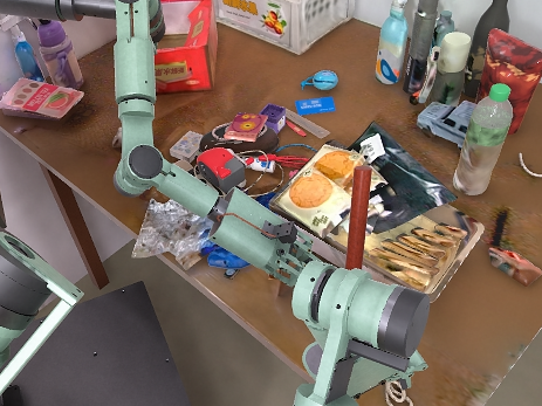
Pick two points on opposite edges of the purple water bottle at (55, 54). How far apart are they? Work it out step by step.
True size ≈ 8.3 cm
Endpoints: (42, 59), (73, 49)
Size in the image = sqrt((73 - 42)^2 + (59 - 49)^2) = 33 px
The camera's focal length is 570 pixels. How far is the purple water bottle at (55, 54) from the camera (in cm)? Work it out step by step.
Depth = focal length * true size / size in the image = 570 * 8.3 / 33 = 143.4 cm
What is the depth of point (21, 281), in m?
0.41
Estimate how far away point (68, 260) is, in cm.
196.2
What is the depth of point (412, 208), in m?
0.96
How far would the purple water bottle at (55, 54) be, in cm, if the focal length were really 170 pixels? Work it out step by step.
Depth = focal length * true size / size in the image = 170 * 8.3 / 33 = 42.8 cm
